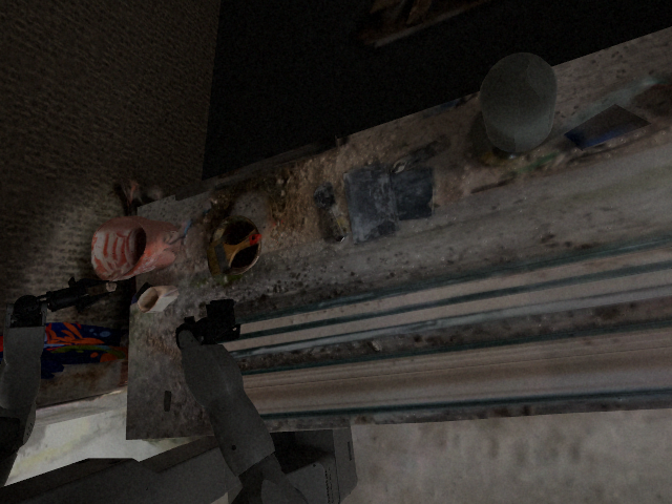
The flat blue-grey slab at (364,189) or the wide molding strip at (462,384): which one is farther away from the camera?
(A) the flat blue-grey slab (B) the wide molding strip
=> (A) the flat blue-grey slab
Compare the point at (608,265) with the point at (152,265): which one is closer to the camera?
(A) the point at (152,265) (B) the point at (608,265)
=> (B) the point at (608,265)
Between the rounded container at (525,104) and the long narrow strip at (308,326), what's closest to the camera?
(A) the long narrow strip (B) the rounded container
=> (B) the rounded container
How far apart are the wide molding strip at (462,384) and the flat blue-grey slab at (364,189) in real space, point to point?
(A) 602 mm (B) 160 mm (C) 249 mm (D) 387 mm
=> (A) 602 mm
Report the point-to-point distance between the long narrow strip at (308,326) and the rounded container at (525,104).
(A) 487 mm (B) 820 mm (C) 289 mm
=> (B) 820 mm
